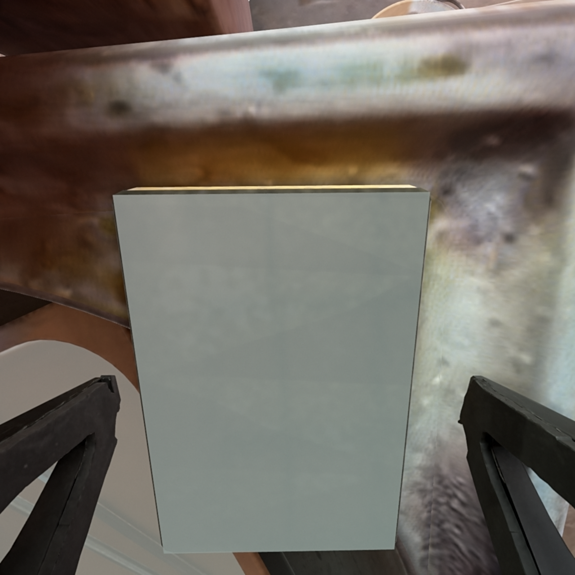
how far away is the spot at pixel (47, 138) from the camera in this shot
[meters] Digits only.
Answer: 0.092
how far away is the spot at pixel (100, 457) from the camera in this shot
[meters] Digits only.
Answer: 0.088
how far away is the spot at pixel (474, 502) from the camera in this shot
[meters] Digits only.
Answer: 0.137
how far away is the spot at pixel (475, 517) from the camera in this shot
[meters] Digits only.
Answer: 0.138
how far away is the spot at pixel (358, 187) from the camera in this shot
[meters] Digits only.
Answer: 0.094
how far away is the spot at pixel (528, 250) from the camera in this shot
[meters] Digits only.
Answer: 0.104
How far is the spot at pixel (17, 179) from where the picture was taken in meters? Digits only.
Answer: 0.103
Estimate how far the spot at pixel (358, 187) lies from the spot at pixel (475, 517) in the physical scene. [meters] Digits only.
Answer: 0.132
